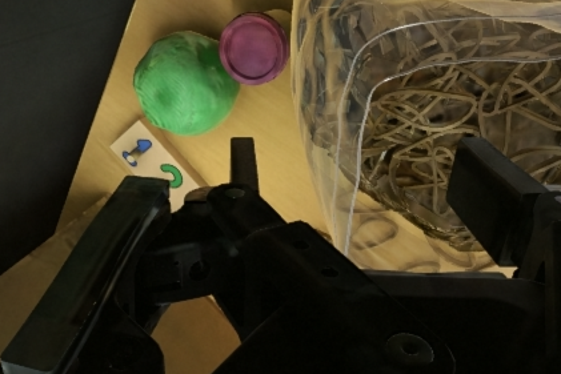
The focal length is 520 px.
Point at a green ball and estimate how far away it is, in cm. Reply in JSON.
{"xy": [188, 100], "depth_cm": 38.0}
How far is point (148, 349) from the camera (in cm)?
7.7
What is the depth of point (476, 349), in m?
0.079
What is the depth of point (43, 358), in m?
0.071
